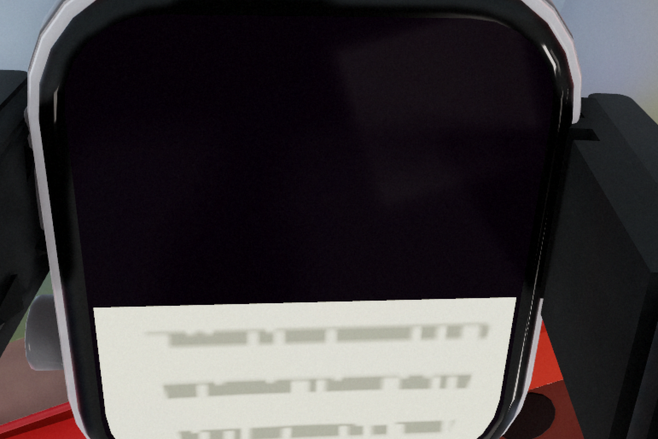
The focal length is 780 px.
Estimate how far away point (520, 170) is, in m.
0.059
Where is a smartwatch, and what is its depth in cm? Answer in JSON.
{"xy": [285, 110], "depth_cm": 5.6}
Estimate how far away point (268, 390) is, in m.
0.066
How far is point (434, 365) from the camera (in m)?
0.067
